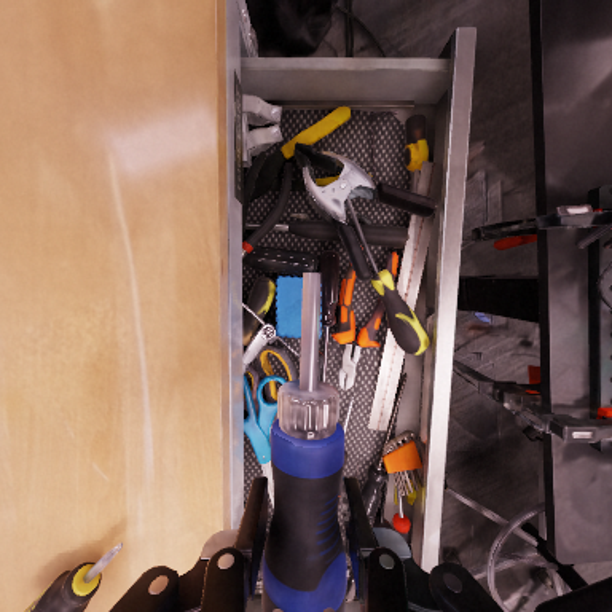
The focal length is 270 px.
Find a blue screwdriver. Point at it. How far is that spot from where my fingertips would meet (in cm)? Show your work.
Where the fingertips would meet: at (305, 491), depth ≈ 13.5 cm
Blue screwdriver: at (308, 455), depth ≈ 10.6 cm
Forward = object depth − fingertip depth = 10.6 − 13.5 = -2.9 cm
Right of the fingertips ≈ 0.1 cm
Down from the fingertips ≈ -3.4 cm
Total distance = √(forward² + right² + down²) = √((-2.9)² + 0.1² + (-3.4)²) = 4.5 cm
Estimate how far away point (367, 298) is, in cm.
30.9
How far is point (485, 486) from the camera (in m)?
1.136
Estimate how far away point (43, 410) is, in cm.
19.9
